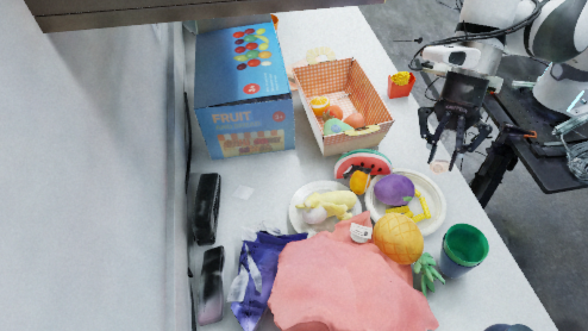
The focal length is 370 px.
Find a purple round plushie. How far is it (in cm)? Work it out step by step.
Pixel: (395, 191)
Opposite edges: (373, 189), (415, 189)
Size in the image = 415 − 373 = 42 px
Real size ≈ 8.9 cm
Distance from the camera = focal length × real size ÷ size in the image = 370 × 8.9 ÷ 42 = 78.4 cm
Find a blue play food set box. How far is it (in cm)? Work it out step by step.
Pixel: (230, 104)
Opposite edges: (194, 91), (289, 81)
Size in the image = √((289 − 194)² + (91 − 81)²) = 96 px
Real size ≈ 20.2 cm
Distance from the camera = focal length × real size ÷ size in the image = 370 × 20.2 ÷ 96 = 77.9 cm
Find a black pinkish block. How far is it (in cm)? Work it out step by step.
Pixel: (210, 316)
Opposite edges: (210, 323), (212, 247)
Size in the image = √((212 − 210)² + (323 − 247)²) = 76 px
Real size ≈ 12.9 cm
Distance from the camera = focal length × real size ÷ size in the image = 370 × 12.9 ÷ 76 = 62.8 cm
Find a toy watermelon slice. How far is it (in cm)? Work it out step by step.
Pixel: (348, 160)
Opposite edges: (334, 164), (389, 160)
Size in the image = √((389 − 334)² + (164 − 160)²) = 55 px
Real size ≈ 12.5 cm
Distance from the camera = focal length × real size ÷ size in the image = 370 × 12.5 ÷ 55 = 84.1 cm
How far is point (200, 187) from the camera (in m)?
0.77
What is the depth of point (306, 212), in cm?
74.3
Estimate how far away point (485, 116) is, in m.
2.37
